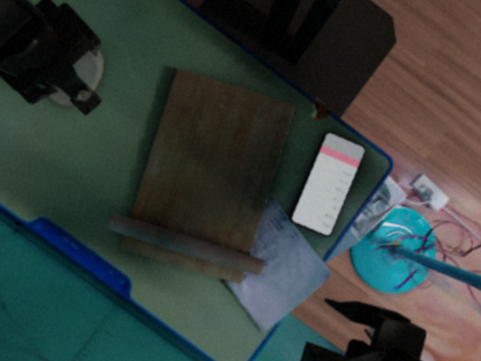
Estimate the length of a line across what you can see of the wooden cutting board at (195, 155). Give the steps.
Actual size: about 19.7 cm
Edges: (153, 143), (272, 179)
Size in pixels = sqrt((272 - 153)^2 + (179 - 143)^2) = 124 px
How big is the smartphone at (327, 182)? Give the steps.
Actual size: about 16.2 cm
Edges: (308, 230), (346, 138)
Size in pixels = sqrt((346 - 308)^2 + (230 - 138)^2) = 100 px
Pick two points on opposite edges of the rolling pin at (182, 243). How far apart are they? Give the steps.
Actual size: about 24.2 cm
Edges: (108, 220), (263, 268)
Size in pixels = sqrt((263 - 108)^2 + (268 - 220)^2) = 162 px
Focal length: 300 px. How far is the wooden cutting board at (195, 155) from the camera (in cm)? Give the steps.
Depth = focal length * actual size / size in pixels = 300 * 19.7 / 124 = 47.7 cm
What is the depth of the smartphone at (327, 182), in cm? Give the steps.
Depth = focal length * actual size / size in pixels = 300 * 16.2 / 100 = 48.6 cm
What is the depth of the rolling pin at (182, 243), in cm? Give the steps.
Depth = focal length * actual size / size in pixels = 300 * 24.2 / 162 = 44.8 cm
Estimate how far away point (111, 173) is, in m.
0.50
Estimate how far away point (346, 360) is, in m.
0.26
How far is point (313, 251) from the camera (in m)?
0.51
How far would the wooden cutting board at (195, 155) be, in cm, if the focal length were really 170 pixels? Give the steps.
Depth = focal length * actual size / size in pixels = 170 * 19.7 / 124 = 27.0 cm
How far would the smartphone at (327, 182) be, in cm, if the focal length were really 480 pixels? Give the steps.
Depth = focal length * actual size / size in pixels = 480 * 16.2 / 100 = 77.8 cm
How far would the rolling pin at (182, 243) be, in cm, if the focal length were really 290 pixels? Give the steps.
Depth = focal length * actual size / size in pixels = 290 * 24.2 / 162 = 43.3 cm
